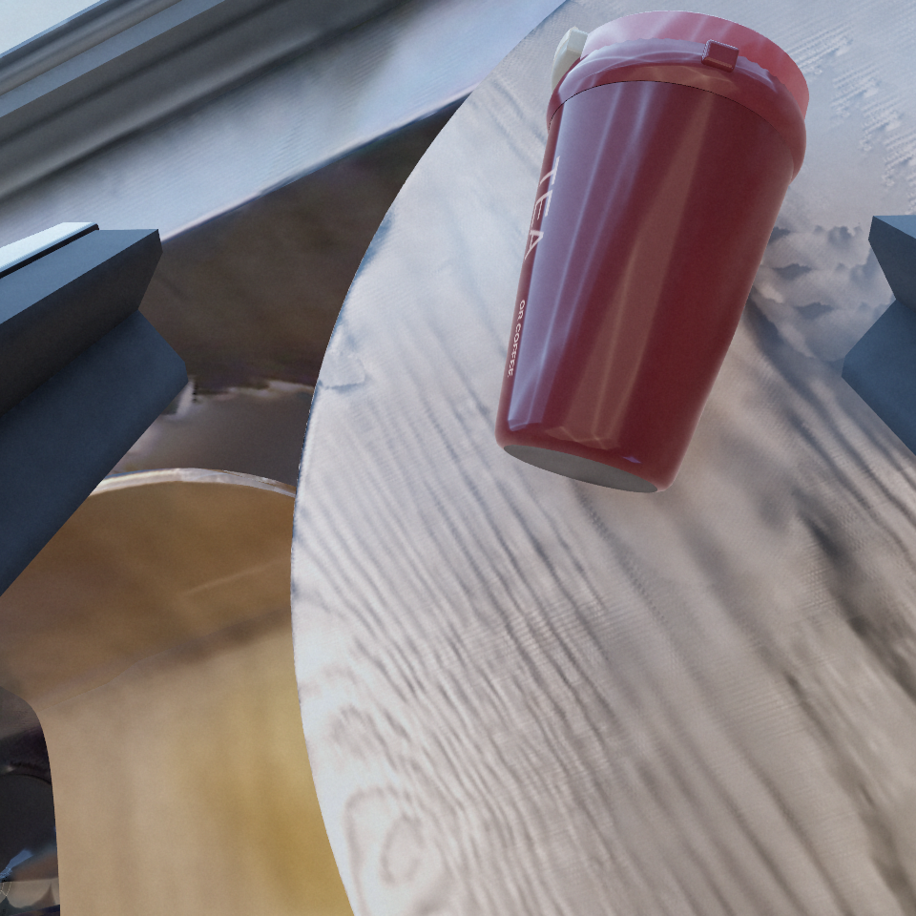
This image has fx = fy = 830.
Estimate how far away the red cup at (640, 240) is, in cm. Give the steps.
Physical span ~ 12.3 cm
Opposite edges: (562, 475), (692, 86)
Apparent span = sqrt((692 - 562)**2 + (475 - 86)**2) = 410 px
Distance = focal length * physical span / apparent span = 830 * 12.3 / 410 = 24.9 cm
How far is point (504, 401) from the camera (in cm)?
26.6
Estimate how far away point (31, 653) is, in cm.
63.0
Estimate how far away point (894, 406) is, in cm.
8.7
